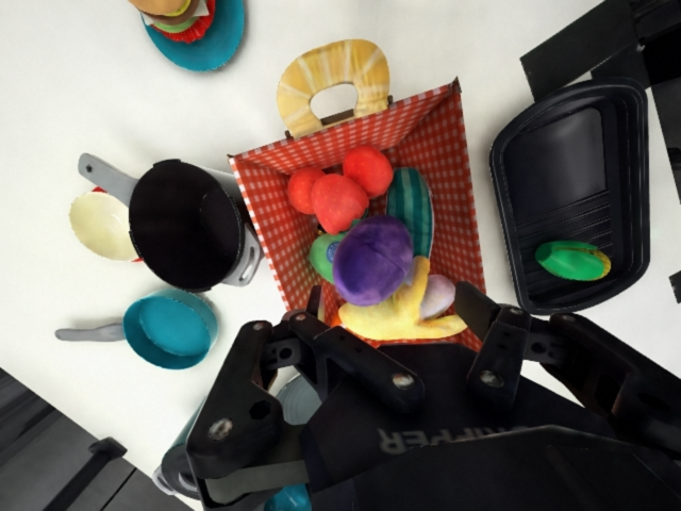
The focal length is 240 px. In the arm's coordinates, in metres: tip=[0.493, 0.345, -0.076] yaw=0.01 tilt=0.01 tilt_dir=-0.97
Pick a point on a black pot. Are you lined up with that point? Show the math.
Black pot: pixel (203, 216)
Spot straight below the gripper: (381, 278)
Offset right in the picture ≈ -0.199 m
Offset up in the picture ≈ 0.037 m
Picture right, in the arm's axes = (cos(yaw), sin(yaw)) = (cos(0.01), sin(0.01)) = (1.000, 0.010)
Picture up, in the arm's axes = (-sin(yaw), cos(yaw)) = (-0.010, 1.000)
Move = offset right · picture right + offset up · picture up = -0.199 · (1.000, 0.010) + 0.037 · (-0.010, 1.000) = (-0.199, 0.035) m
Goal = tip + move = (0.493, 0.345) + (-0.199, 0.035) = (0.294, 0.380) m
Length of the move = √((-0.199)² + 0.035²) = 0.202 m
Lined up (within 0.02 m)? 0.202 ≥ 0.02, so no
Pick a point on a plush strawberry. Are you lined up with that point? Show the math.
Plush strawberry: pixel (348, 205)
Spot straight below the gripper: (381, 278)
Offset right in the picture ≈ -0.023 m
Offset up in the picture ≈ 0.052 m
Picture right, in the arm's axes = (cos(yaw), sin(yaw)) = (cos(0.01), sin(0.01)) = (1.000, 0.010)
Picture up, in the arm's axes = (-sin(yaw), cos(yaw)) = (-0.010, 1.000)
Move = offset right · picture right + offset up · picture up = -0.023 · (1.000, 0.010) + 0.052 · (-0.010, 1.000) = (-0.024, 0.052) m
Goal = tip + move = (0.493, 0.345) + (-0.024, 0.052) = (0.469, 0.397) m
Length of the move = √((-0.024)² + 0.052²) = 0.057 m
Lined up (within 0.02 m)? 0.057 ≥ 0.02, so no
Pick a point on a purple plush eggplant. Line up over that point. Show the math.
Purple plush eggplant: pixel (355, 263)
Spot straight below the gripper: (381, 278)
Offset right in the picture ≈ -0.019 m
Offset up in the picture ≈ 0.012 m
Picture right, in the arm's axes = (cos(yaw), sin(yaw)) = (cos(0.01), sin(0.01)) = (1.000, 0.010)
Picture up, in the arm's axes = (-sin(yaw), cos(yaw)) = (-0.010, 1.000)
Move = offset right · picture right + offset up · picture up = -0.019 · (1.000, 0.010) + 0.012 · (-0.010, 1.000) = (-0.019, 0.012) m
Goal = tip + move = (0.493, 0.345) + (-0.019, 0.012) = (0.474, 0.357) m
Length of the move = √((-0.019)² + 0.012²) = 0.022 m
Lined up before moving (within 0.02 m)? 0.022 ≥ 0.02, so no
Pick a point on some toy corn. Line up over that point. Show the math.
Toy corn: pixel (558, 262)
Spot straight below the gripper: (381, 278)
Offset right in the picture ≈ 0.217 m
Offset up in the picture ≈ -0.025 m, ignoring height (the point only appears above the landing spot because of the viewpoint)
Picture right, in the arm's axes = (cos(yaw), sin(yaw)) = (cos(0.01), sin(0.01)) = (1.000, 0.010)
Picture up, in the arm's axes = (-sin(yaw), cos(yaw)) = (-0.010, 1.000)
Move = offset right · picture right + offset up · picture up = 0.217 · (1.000, 0.010) + (-0.025) · (-0.010, 1.000) = (0.217, -0.023) m
Goal = tip + move = (0.493, 0.345) + (0.217, -0.023) = (0.710, 0.322) m
Length of the move = √(0.217² + (-0.023)²) = 0.218 m
Lined up before moving (within 0.02 m)? 0.218 ≥ 0.02, so no
